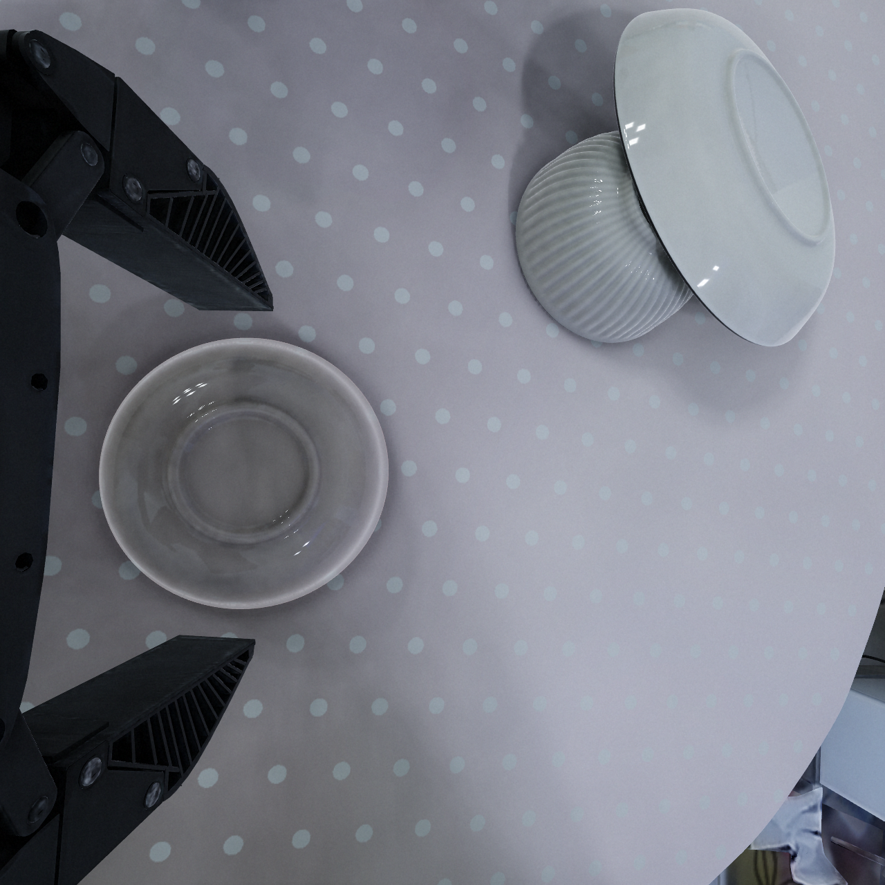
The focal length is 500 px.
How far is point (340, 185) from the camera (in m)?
0.266
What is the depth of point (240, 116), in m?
0.253
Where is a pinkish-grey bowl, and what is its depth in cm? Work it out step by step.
Location: (249, 421)
Edges: (243, 338), (243, 609)
Size in the image = 609 - 338 = 271 px
Real size: about 10.5 cm
Distance from the camera = focal length * real size / size in the image = 500 * 10.5 / 271 = 19.4 cm
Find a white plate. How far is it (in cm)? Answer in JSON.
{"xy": [720, 134], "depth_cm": 24.0}
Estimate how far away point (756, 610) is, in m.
0.337
